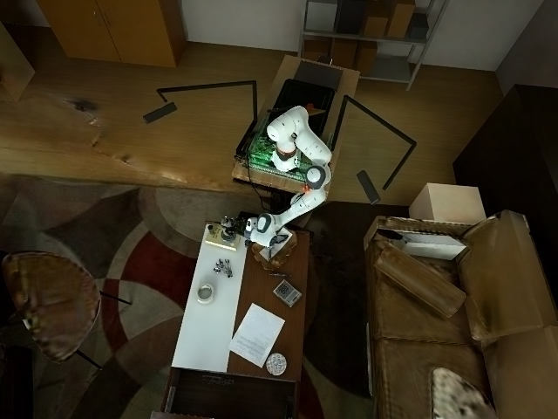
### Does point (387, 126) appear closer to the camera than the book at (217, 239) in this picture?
Yes

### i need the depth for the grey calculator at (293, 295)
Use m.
1.96

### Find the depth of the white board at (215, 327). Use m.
1.87

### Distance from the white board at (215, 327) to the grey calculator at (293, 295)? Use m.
0.48

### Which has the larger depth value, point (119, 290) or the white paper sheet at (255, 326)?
point (119, 290)

